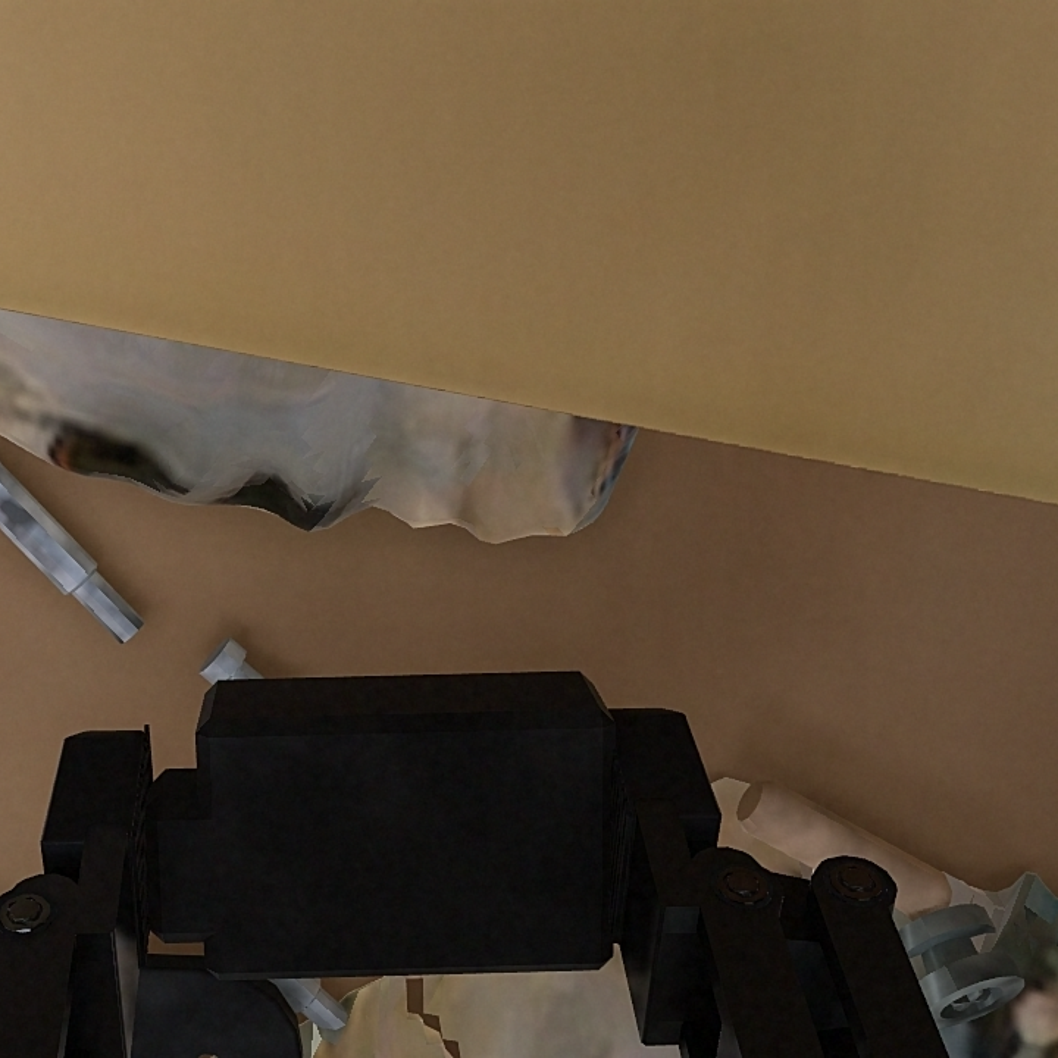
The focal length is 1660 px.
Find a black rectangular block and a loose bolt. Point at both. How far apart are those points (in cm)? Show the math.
Black rectangular block: pixel (394, 826), depth ≈ 16.6 cm
Loose bolt: pixel (59, 563), depth ≈ 21.8 cm
Offset across the image ≈ 4.9 cm
Depth offset = 21.8 − 16.6 = 5.2 cm
Total distance = √(offset across the image² + depth offset²) = √(4.9² + 5.2²) = 7.1 cm
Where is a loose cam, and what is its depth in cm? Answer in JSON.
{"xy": [947, 944], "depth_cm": 21.9}
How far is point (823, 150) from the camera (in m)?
0.084
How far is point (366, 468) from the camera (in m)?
0.203
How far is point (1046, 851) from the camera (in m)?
0.235
